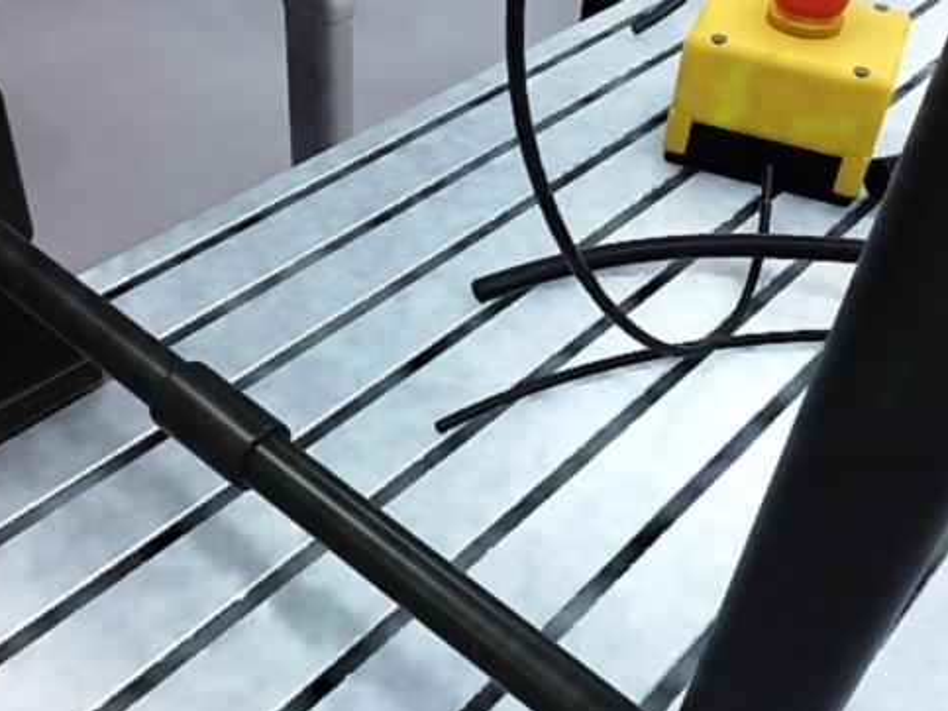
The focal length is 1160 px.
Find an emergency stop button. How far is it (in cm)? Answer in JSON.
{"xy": [839, 57], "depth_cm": 41.5}
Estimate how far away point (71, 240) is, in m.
1.639
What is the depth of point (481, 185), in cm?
43.7
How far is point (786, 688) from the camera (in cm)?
16.2
